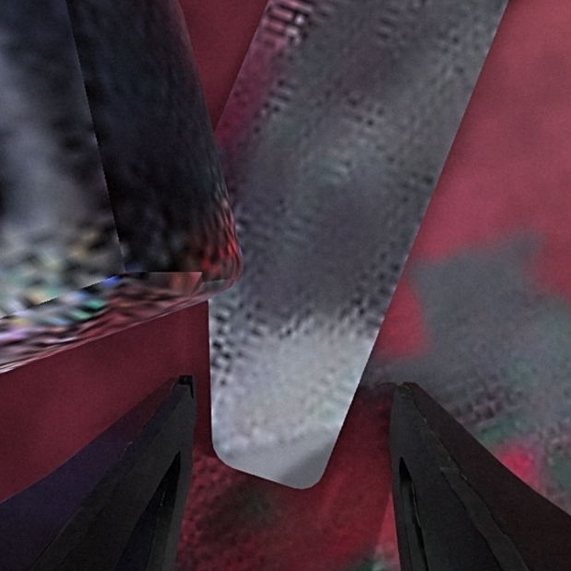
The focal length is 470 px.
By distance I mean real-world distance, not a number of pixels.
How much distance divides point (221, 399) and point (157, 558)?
0.086 ft

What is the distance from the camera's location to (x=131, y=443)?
0.071 metres

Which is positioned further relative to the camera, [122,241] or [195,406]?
[195,406]

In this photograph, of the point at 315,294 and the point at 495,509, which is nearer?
the point at 495,509

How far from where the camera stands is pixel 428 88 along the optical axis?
0.270ft

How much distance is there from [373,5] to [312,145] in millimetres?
28

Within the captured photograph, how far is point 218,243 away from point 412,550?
0.063m

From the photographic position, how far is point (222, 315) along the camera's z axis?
0.293ft

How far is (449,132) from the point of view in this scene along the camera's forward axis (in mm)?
83

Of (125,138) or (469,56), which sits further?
(469,56)

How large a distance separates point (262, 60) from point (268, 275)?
40 mm

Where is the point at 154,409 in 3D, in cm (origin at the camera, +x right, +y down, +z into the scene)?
(-2.2, 2.0, 8.2)

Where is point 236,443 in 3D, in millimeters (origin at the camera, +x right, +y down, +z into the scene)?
(-9, 29, 92)

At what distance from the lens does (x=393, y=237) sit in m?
0.086

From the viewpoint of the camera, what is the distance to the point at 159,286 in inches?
1.76

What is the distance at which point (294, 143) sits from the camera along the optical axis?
8.5cm

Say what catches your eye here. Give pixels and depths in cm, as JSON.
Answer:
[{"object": "flat silver metal plate", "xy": [375, 16], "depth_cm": 8.1}]

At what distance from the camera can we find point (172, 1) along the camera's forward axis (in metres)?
0.056
